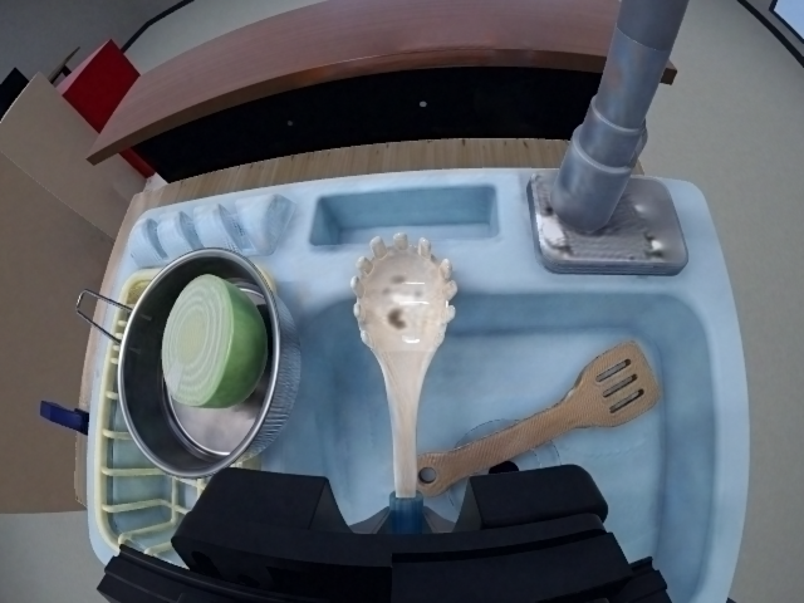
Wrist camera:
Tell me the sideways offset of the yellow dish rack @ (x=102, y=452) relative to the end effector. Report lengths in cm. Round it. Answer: 19 centimetres left.
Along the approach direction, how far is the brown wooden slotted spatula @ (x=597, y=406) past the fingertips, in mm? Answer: 38 millimetres.
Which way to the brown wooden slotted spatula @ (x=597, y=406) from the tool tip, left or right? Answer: Right.
